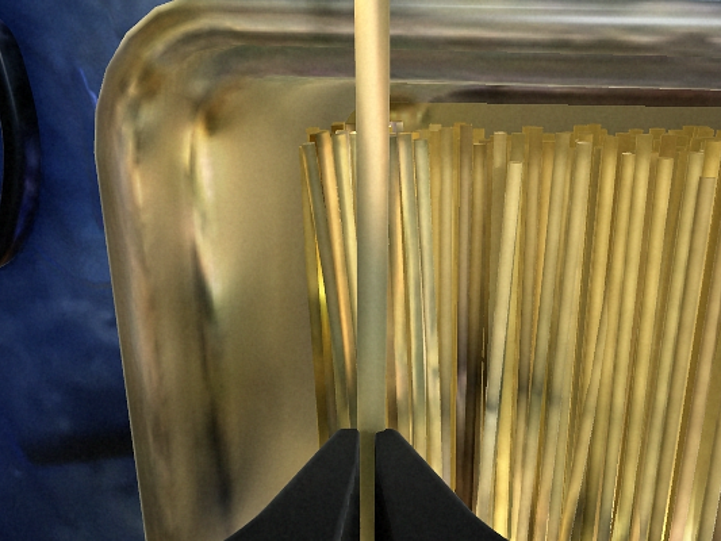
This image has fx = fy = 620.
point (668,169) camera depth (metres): 0.157
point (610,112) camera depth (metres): 0.182
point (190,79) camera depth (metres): 0.113
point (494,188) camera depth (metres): 0.180
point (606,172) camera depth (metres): 0.164
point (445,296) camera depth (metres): 0.198
